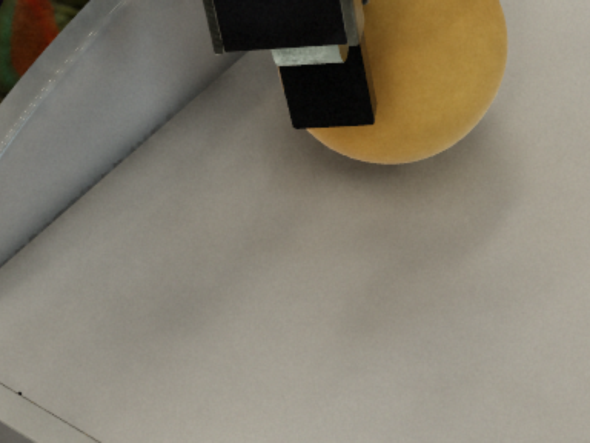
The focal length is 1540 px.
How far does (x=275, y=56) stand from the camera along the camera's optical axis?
0.357 m

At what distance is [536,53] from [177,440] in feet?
0.601

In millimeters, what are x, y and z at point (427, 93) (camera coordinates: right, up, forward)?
(35, 33, 400)

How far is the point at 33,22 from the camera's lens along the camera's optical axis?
1.346m

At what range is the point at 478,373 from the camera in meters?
0.386

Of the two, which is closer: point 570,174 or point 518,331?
point 518,331

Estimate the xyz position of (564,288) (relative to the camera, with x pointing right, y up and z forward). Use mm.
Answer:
(71, -18, 407)

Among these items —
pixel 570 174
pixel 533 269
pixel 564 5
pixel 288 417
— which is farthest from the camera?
pixel 564 5

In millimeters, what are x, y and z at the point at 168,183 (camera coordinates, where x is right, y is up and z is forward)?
(-35, 10, 430)

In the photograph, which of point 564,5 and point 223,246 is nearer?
point 223,246

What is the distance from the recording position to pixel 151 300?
0.399 metres

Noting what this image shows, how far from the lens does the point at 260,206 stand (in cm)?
42.5

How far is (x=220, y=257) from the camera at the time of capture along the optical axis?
41.0 cm

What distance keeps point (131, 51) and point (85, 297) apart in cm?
6.9

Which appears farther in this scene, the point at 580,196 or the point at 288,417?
the point at 580,196

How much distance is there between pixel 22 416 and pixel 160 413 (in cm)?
3.3

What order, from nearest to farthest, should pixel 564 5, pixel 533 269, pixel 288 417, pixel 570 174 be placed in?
pixel 288 417 < pixel 533 269 < pixel 570 174 < pixel 564 5

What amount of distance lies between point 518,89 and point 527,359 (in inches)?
4.17

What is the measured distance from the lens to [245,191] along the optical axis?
0.429 meters

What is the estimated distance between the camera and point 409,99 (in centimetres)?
40.0

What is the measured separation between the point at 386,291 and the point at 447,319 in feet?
0.059

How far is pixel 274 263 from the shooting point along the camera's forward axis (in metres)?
0.410

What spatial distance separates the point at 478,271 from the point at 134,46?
4.36 inches
